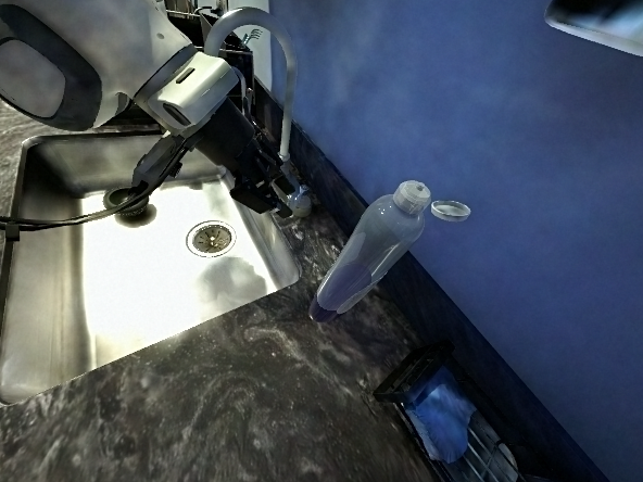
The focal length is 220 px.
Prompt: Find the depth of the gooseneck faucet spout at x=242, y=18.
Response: 27.5 cm

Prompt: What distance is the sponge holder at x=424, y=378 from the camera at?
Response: 26.5 cm

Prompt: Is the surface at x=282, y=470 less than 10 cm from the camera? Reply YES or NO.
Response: NO

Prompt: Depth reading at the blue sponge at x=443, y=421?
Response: 26.2 cm

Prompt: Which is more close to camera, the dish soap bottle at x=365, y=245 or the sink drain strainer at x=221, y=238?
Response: the dish soap bottle

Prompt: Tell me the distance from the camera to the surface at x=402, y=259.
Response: 37.4 cm

